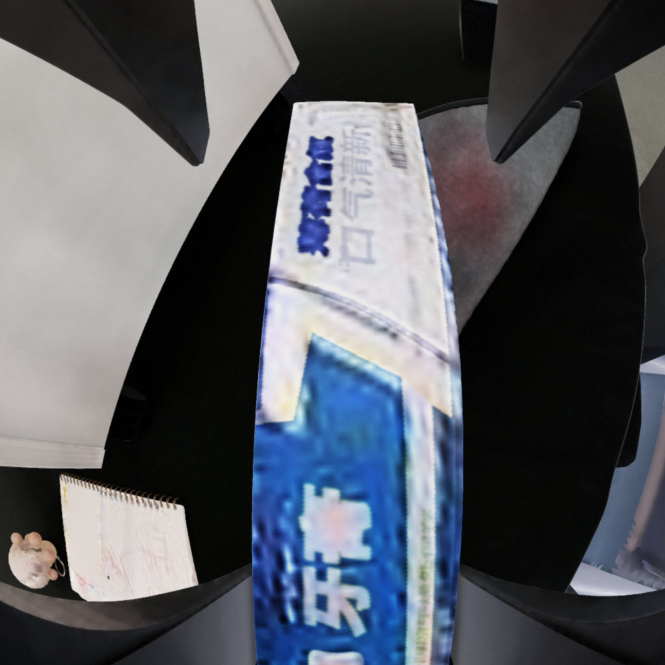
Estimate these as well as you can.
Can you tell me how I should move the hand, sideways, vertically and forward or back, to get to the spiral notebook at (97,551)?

Move the gripper 0.261 metres left, 0.184 metres down and 0.095 metres forward.

